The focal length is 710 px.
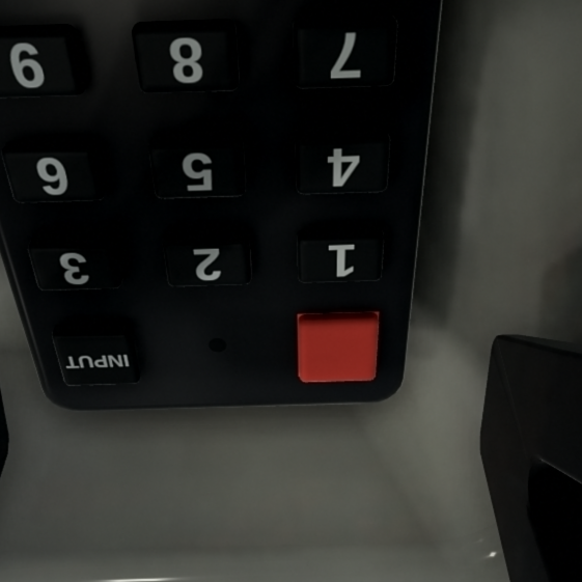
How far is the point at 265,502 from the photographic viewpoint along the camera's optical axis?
9.6 cm

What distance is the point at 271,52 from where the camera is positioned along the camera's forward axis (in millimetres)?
66

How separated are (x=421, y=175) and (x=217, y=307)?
27mm

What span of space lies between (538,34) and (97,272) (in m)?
0.050

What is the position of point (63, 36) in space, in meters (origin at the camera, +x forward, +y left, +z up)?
(0.063, 0.020, 0.023)

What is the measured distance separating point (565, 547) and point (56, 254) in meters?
0.057

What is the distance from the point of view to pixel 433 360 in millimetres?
97

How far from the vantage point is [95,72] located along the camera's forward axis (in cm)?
6.7

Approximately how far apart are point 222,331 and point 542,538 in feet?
0.136

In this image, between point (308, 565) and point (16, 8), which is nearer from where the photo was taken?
point (16, 8)

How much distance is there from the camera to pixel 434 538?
0.309 ft

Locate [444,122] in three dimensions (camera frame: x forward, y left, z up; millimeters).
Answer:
(81, -17, 19)

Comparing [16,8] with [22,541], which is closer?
[16,8]

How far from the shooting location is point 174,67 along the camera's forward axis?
0.065m

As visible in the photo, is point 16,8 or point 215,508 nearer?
point 16,8

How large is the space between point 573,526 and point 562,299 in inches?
0.94

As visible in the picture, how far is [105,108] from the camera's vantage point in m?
0.069

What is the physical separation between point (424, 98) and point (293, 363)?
0.116ft

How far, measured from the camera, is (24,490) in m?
0.097

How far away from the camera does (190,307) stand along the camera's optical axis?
0.269 feet

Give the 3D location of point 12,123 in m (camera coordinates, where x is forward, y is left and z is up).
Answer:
(0.069, 0.027, 0.016)
